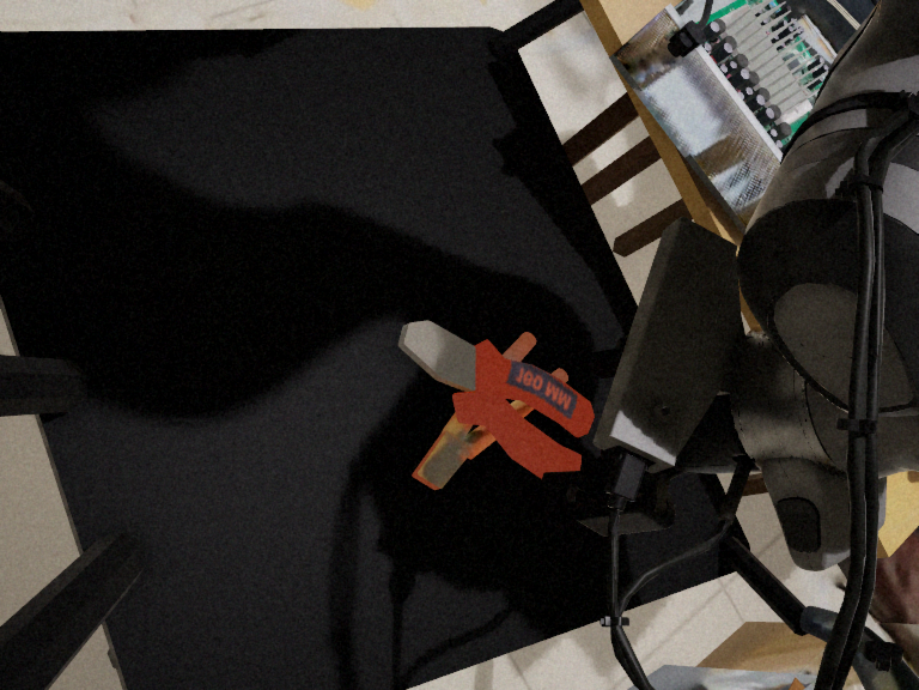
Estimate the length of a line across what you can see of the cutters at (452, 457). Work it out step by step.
Actual size ≈ 4.7 cm
Edge pixels: (431, 488), (470, 432)
Apparent size = √((470 - 431)² + (488 - 432)²) = 68 px
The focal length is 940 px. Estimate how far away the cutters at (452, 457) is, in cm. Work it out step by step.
Distance = focal length × actual size / apparent size = 940 × 4.7 / 68 = 65.0 cm
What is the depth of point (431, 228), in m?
0.679
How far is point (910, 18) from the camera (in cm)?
40.6
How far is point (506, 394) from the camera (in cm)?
64.9
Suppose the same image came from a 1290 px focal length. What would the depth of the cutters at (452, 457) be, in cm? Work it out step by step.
Distance = focal length × actual size / apparent size = 1290 × 4.7 / 68 = 89.2 cm
